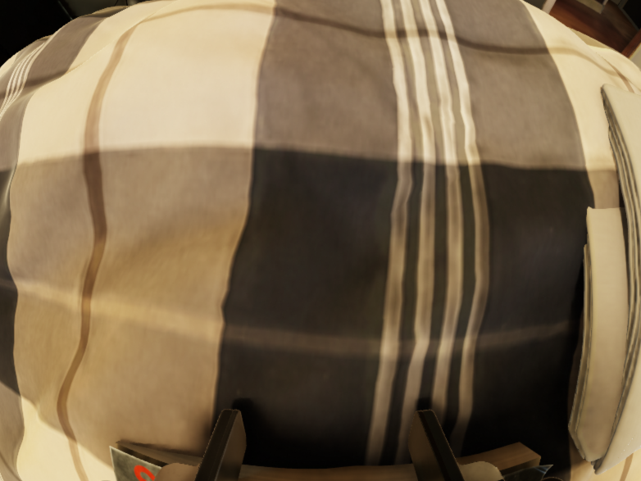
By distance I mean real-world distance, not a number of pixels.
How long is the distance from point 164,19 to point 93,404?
18.2 cm

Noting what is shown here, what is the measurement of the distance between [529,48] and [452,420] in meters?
0.192

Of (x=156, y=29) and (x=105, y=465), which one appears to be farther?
(x=156, y=29)

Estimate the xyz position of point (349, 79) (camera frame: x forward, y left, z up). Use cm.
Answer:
(11.0, -1.2, 6.8)

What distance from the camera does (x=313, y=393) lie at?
0.100 meters

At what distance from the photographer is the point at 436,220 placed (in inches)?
4.35

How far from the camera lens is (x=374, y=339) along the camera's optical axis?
102 millimetres

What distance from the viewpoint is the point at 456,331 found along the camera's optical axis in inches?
3.89

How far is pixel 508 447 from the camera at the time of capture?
0.085m

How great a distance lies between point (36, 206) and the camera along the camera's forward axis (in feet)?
0.323

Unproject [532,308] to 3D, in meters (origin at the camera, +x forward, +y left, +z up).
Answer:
(0.099, -0.090, -0.031)

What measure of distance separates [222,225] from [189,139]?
0.038 meters

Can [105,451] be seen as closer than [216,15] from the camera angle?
Yes

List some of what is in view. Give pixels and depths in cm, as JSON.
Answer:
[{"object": "folded sheet", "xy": [606, 338], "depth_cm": 7.5}]

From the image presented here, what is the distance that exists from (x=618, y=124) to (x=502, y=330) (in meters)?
0.119

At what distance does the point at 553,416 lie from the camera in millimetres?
89

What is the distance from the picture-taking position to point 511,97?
0.358ft
